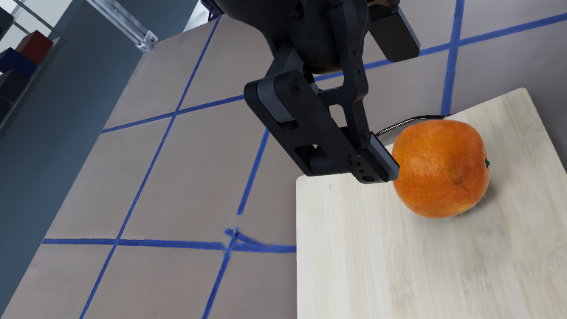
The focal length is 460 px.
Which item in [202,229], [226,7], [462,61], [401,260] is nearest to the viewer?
[226,7]

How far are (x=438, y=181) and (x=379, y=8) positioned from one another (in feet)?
0.433

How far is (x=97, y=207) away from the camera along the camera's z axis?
30.98 inches

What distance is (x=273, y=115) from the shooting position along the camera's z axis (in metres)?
0.196

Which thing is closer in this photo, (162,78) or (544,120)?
(544,120)

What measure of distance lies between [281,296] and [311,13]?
32.6cm

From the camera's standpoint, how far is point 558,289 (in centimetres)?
30.5

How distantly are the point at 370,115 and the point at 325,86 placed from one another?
9.8 cm

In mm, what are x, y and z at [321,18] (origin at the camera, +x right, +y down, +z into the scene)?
(17, -63, 206)

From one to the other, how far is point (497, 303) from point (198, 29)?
78.3cm

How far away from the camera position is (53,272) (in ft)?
2.483

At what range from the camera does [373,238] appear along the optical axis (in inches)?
16.15

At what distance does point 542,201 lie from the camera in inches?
13.45

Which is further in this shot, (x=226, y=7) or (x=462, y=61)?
(x=462, y=61)

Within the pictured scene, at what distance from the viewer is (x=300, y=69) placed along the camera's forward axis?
20.1 cm

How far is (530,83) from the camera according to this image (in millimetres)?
422

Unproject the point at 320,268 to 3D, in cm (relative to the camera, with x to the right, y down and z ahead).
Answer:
(3.4, 10.0, 42.6)
